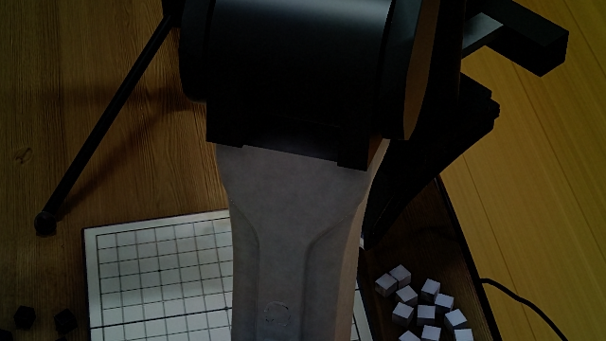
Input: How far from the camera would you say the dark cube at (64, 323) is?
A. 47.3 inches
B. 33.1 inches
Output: B. 33.1 inches
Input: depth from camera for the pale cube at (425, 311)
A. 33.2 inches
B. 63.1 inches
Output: A. 33.2 inches
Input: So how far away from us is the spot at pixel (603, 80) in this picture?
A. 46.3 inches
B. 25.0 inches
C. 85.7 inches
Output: C. 85.7 inches
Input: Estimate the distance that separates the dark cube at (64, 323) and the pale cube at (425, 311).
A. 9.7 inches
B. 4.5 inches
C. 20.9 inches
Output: A. 9.7 inches
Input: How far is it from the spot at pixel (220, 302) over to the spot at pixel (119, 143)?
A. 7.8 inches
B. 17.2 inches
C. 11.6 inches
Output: A. 7.8 inches
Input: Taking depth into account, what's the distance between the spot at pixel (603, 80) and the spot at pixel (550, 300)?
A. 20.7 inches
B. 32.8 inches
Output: A. 20.7 inches
